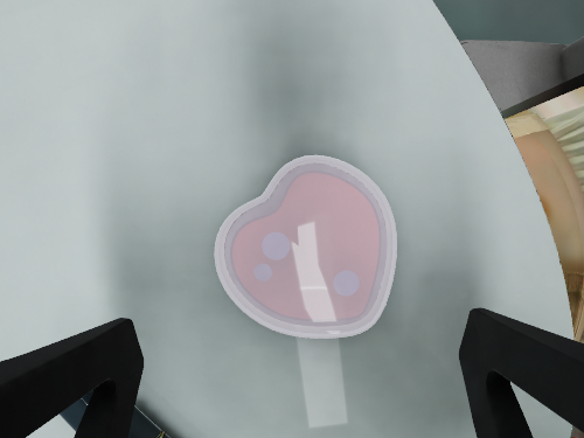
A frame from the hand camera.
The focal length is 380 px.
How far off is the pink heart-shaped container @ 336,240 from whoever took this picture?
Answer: 104 millimeters
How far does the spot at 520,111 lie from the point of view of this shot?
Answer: 267 millimeters
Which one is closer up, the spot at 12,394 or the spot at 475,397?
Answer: the spot at 12,394
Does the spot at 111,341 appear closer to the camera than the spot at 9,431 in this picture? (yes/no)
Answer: no
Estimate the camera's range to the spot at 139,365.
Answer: 80 millimeters
